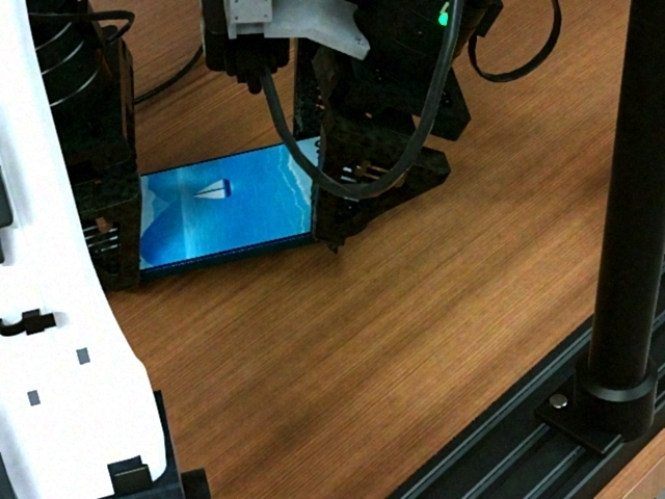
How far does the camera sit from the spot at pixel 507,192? ~0.774 metres.
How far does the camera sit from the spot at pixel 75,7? ~0.656 metres.
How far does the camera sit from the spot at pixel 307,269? ~0.740 metres.
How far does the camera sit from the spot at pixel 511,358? ~0.680 metres.
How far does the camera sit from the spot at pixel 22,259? ~0.379 metres.
